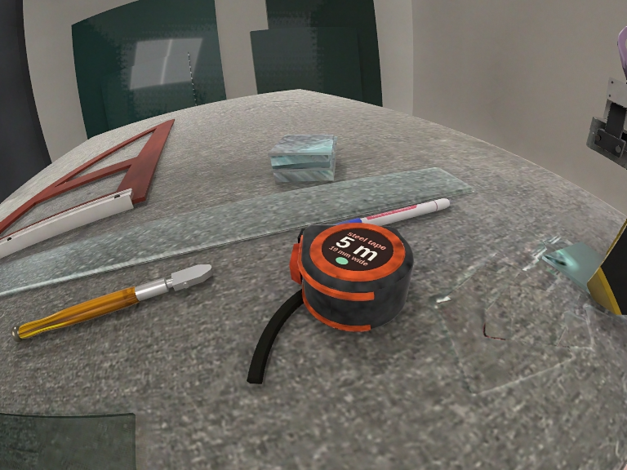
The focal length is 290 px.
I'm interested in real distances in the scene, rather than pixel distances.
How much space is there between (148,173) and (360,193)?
319mm

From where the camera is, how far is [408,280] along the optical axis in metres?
0.141

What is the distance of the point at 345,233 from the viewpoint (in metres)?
0.164

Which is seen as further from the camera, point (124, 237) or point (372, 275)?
point (124, 237)

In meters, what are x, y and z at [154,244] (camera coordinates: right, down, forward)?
(-0.139, 0.008, 0.225)

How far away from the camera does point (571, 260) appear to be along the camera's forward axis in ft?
0.543

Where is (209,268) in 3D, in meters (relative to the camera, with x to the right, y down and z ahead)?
(-0.072, 0.023, 0.188)

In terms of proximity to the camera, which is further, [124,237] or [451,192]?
[451,192]

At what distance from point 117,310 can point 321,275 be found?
14.6 centimetres

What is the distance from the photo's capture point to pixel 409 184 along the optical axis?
0.942ft

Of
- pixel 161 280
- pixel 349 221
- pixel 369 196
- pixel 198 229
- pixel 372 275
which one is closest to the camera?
pixel 372 275

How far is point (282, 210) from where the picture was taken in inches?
10.14

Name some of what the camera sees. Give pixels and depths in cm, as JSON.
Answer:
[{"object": "glass cutter", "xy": [179, 282], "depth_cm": 17.6}, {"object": "tape measure", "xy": [368, 261], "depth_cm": 14.2}, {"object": "long patterned glass strip", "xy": [26, 272], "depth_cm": 19.7}]

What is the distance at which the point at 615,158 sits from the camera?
0.111m

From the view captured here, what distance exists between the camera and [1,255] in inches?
9.09

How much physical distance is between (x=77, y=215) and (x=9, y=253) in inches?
5.67

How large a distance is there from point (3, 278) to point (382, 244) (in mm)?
399

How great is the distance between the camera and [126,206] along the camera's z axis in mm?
298
